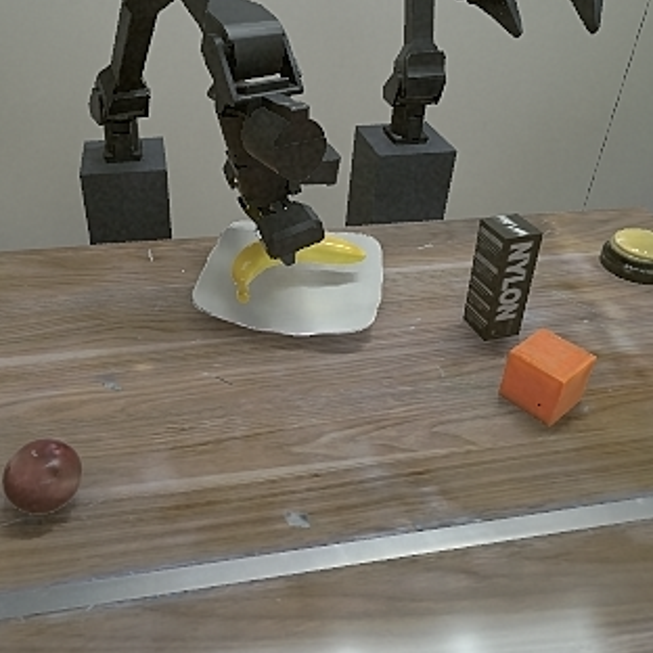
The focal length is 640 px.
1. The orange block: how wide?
~3.2 in
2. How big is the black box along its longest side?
~5.4 in
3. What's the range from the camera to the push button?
~30.3 in
